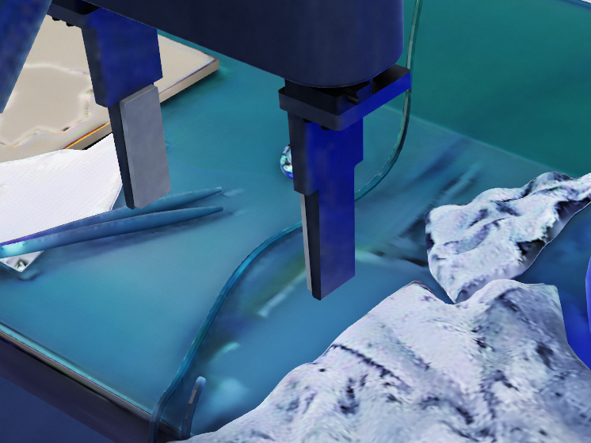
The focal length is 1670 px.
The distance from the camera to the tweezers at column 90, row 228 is 0.82 meters.
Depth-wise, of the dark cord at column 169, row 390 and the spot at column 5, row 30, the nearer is the spot at column 5, row 30.
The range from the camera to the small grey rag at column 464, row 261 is 0.78 meters.
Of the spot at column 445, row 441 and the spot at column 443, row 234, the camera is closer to the spot at column 445, row 441.
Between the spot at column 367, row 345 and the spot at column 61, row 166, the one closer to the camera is the spot at column 367, row 345.
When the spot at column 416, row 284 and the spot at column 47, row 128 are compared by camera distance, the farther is the spot at column 47, row 128.
